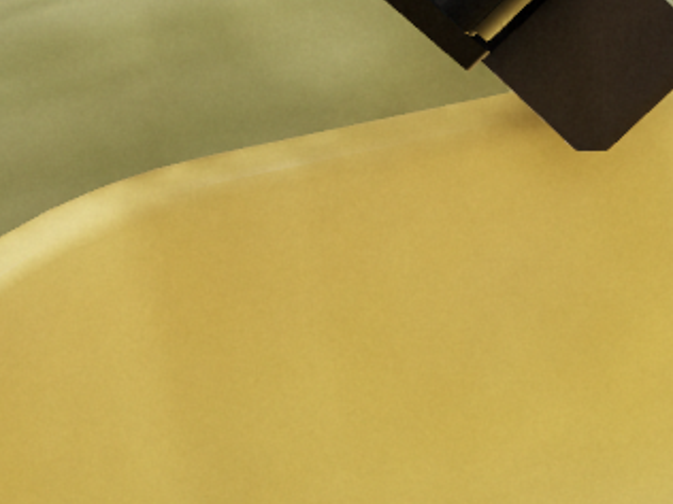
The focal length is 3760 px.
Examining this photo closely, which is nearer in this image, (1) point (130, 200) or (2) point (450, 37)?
(2) point (450, 37)

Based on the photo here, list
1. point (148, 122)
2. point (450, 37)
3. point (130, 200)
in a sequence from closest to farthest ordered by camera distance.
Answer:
point (450, 37) → point (130, 200) → point (148, 122)

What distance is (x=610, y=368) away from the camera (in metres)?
0.435

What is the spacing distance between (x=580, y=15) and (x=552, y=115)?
0.011 m

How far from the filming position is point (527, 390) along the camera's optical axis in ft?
1.425

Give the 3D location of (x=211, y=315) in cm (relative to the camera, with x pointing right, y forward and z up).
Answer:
(-1.4, 41.7, -0.7)

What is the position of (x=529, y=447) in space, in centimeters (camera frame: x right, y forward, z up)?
(2.3, 44.0, -2.3)

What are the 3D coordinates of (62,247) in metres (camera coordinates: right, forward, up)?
(-0.029, 0.403, 0.000)

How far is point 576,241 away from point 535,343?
1.5cm

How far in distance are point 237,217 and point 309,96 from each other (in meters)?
0.105

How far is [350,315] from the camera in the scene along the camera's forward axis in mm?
422

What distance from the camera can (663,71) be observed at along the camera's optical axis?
15.38 inches

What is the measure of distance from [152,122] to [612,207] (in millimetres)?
107

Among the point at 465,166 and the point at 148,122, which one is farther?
the point at 148,122

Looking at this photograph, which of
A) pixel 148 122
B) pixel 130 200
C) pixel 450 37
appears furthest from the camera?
pixel 148 122

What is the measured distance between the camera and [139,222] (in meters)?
0.406

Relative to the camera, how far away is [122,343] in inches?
16.30

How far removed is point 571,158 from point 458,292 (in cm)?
2.1

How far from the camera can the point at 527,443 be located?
0.439 metres

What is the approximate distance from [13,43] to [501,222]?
12.5cm

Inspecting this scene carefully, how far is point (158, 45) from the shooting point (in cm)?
52.2

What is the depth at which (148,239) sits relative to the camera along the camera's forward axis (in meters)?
0.408
